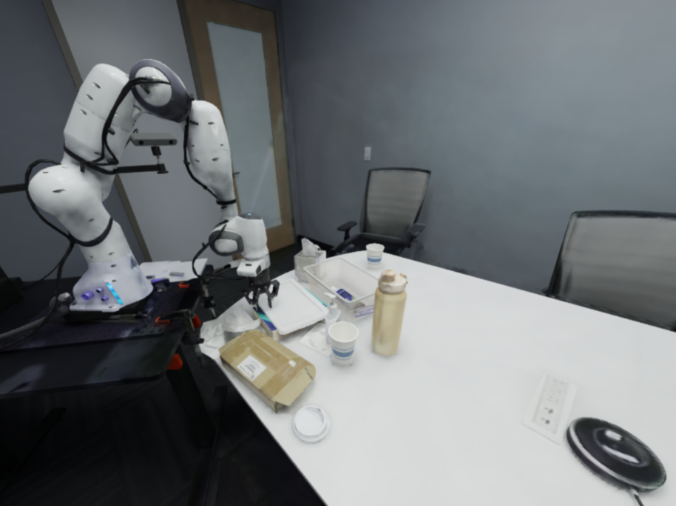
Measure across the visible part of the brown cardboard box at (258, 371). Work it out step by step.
True span ≈ 15.8 cm
Edges: (246, 386), (283, 345)
Span in pixels = √((283 - 246)² + (386 - 345)²) = 55 px
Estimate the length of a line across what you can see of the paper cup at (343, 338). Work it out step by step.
True span ≈ 13.4 cm
Edges: (341, 321), (348, 365)
Span in pixels = √((348 - 341)² + (365 - 321)²) = 45 px
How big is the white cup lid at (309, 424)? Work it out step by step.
True span ≈ 9.2 cm
Edges: (291, 424), (329, 424)
Span in pixels = 329 - 291 = 38 px
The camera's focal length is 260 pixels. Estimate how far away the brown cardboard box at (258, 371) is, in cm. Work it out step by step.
Depth = focal length × true span / span in pixels = 260 × 15.8 / 55 = 74.7 cm
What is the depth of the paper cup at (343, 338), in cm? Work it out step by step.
Depth = focal length × true span / span in pixels = 260 × 13.4 / 45 = 77.4 cm
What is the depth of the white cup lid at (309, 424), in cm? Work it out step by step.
Depth = focal length × true span / span in pixels = 260 × 9.2 / 38 = 62.9 cm
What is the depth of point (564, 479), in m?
0.52
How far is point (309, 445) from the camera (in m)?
0.60
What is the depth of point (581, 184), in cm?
153.5
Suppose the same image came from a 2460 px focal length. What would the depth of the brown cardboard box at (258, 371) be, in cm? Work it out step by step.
Depth = focal length × true span / span in pixels = 2460 × 15.8 / 55 = 706.7 cm
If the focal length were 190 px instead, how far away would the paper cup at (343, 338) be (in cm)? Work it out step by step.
Depth = focal length × true span / span in pixels = 190 × 13.4 / 45 = 56.6 cm
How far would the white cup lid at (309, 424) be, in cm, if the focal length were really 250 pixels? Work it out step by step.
Depth = focal length × true span / span in pixels = 250 × 9.2 / 38 = 60.5 cm
